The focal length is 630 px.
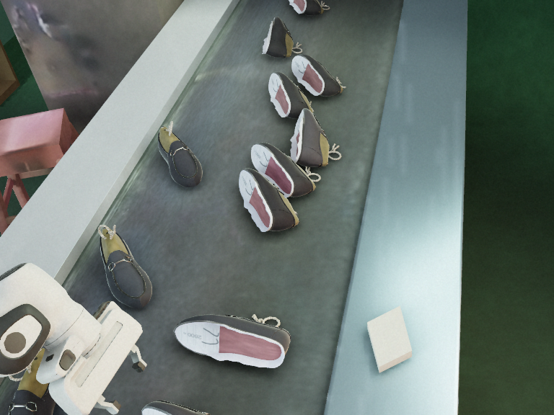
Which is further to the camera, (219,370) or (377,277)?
(377,277)

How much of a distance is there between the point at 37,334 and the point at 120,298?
1.330ft

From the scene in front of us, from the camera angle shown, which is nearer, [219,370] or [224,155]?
[219,370]

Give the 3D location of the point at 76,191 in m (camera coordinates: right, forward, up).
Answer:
(-0.533, 1.680, 0.043)

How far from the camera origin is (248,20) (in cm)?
243.8

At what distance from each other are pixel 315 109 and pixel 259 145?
30.8 centimetres

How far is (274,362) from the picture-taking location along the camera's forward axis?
3.961 feet

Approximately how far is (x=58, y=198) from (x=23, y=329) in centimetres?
75.0

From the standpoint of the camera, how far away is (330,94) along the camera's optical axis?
1.93 meters

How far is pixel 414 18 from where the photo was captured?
87.89 inches

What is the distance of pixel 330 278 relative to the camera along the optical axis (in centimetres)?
139.1

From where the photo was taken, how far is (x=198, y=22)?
2.39m

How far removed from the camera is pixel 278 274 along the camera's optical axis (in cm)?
141.9

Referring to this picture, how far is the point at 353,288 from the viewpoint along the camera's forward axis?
1.33 meters

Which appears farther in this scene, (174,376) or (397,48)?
(397,48)

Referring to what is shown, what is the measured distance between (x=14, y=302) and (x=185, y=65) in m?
1.32

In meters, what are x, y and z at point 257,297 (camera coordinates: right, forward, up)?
(-0.042, 1.374, -0.197)
